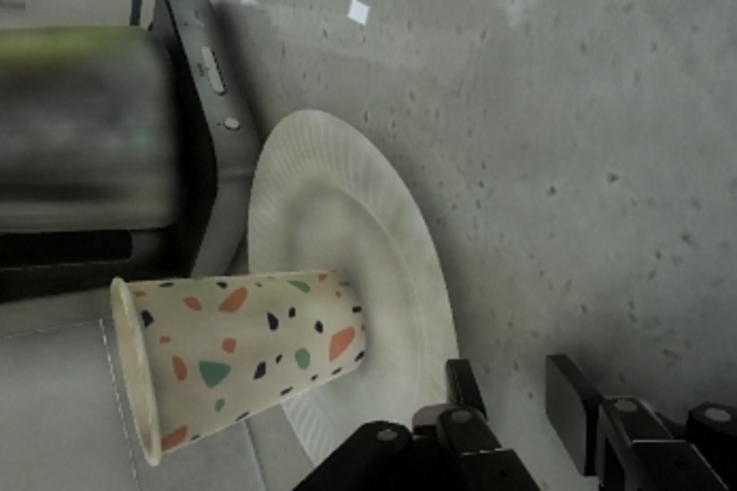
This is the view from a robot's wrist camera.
To be in line with the steel coffee carafe @ [109, 100], the fingertips should slide 8.6 inches to the left.
Between the point at [35, 73] and the speckled paper cup @ [198, 377], the end effector is closest to the speckled paper cup @ [198, 377].
The TCP, moving up or down in the tool frame to center on the steel coffee carafe @ [109, 100], needs to go 4.4 inches up.
Right now, the point at [164, 345] is 5.4 inches from the gripper tips.
